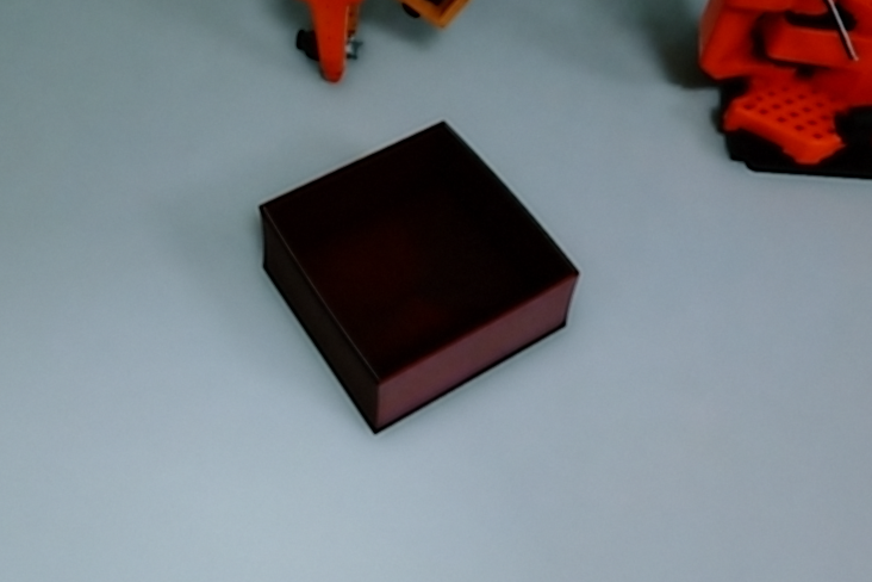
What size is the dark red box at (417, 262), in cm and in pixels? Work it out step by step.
Real span ≈ 12.9 cm
Opposite edges: (302, 328), (522, 203)
Apparent span = √((522 − 302)² + (328 − 203)²) = 253 px
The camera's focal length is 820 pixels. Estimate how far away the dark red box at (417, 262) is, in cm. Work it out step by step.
Depth = focal length × real span / apparent span = 820 × 12.9 / 253 = 41.8 cm
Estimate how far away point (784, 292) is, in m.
0.449
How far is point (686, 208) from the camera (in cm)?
47.5
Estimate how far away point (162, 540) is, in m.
0.388
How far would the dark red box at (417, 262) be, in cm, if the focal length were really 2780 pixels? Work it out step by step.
Depth = focal length × real span / apparent span = 2780 × 12.9 / 253 = 141.7 cm
